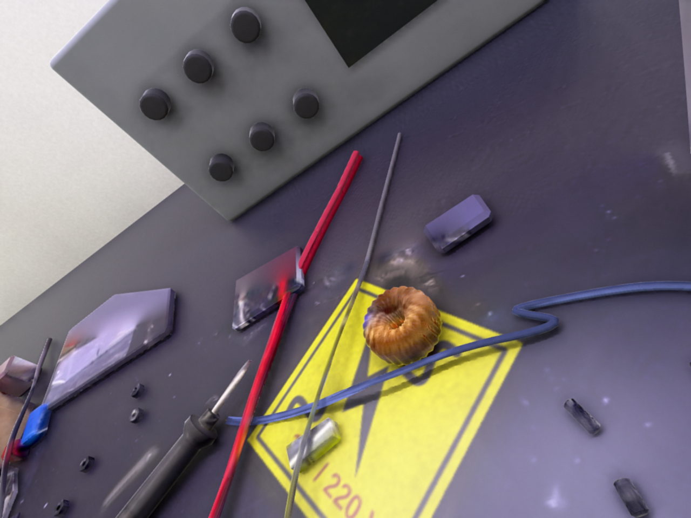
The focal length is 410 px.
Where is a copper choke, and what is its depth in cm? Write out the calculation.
Pixel: (401, 331)
Edges: (374, 353), (429, 298)
Size in pixels = sqrt((429 - 374)**2 + (353 - 298)**2) = 78 px
Physical size ~ 3.1 cm
Depth = focal length * physical size / size in pixels = 410 * 3.1 / 78 = 16.3 cm
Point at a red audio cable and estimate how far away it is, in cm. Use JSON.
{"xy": [256, 387], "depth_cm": 20.4}
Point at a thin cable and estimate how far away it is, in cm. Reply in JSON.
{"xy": [336, 341], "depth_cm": 18.9}
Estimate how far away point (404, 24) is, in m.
0.269
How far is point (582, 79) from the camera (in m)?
0.211
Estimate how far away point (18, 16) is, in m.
0.376
